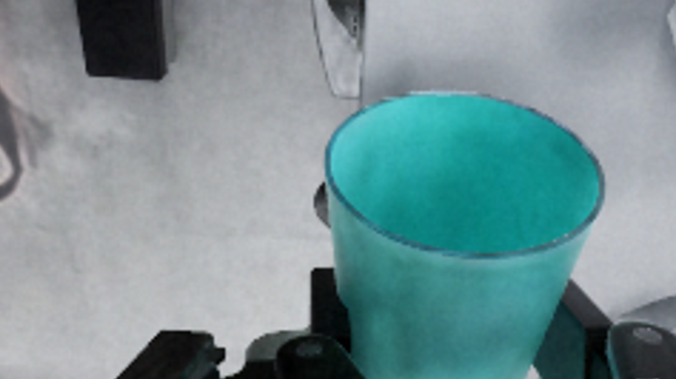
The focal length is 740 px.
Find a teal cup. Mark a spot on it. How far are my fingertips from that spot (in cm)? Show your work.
Where the fingertips would meet: pixel (429, 300), depth ≈ 17.1 cm
Teal cup: pixel (472, 206), depth ≈ 16.5 cm
Ahead = object depth − fingertip depth = 16.5 − 17.1 = -0.6 cm
Right of the fingertips ≈ 0.9 cm
Down from the fingertips ≈ -2.2 cm
Straight-line distance = √(ahead² + right² + down²) = √((-0.6)² + 0.9² + (-2.2)²) = 2.5 cm
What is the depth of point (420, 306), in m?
0.125
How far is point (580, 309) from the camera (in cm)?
14.0
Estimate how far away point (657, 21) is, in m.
0.163
